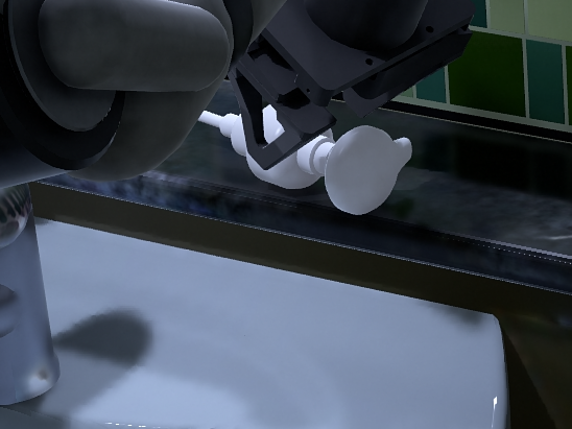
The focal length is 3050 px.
If you stretched a string from the spot at pixel (55, 145) straight to the spot at pixel (196, 10), how long would it be, in metres? -> 0.09 m or so.
Is the distance from the camera to the spot at pixel (196, 10) smaller than the distance from the camera to the spot at pixel (336, 20)? (Y/N) -> Y.
Depth to the spot at pixel (225, 424), please. I need it in metres. -> Depth: 1.50 m.
Between the spot at pixel (84, 401) and the spot at pixel (225, 424), how far is it, in metres? -> About 0.08 m, straight-line.
The spot at pixel (55, 145) and the spot at pixel (30, 284): how much farther off is the second one, in metres? -> The spot at pixel (30, 284) sits 0.49 m further back.
distance from camera to the spot at pixel (87, 379), in metres? -> Looks like 1.55 m.
